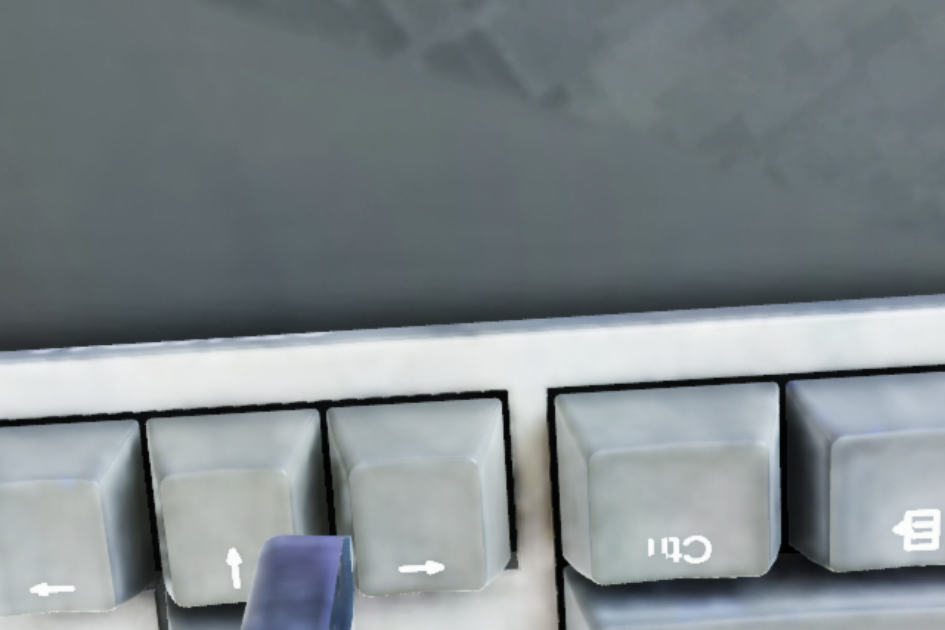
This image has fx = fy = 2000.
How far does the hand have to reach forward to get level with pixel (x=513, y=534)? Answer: about 4.6 cm
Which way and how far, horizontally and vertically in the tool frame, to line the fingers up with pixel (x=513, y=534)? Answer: 3.0 cm to the left, 1.8 cm down
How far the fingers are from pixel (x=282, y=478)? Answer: about 6.1 cm
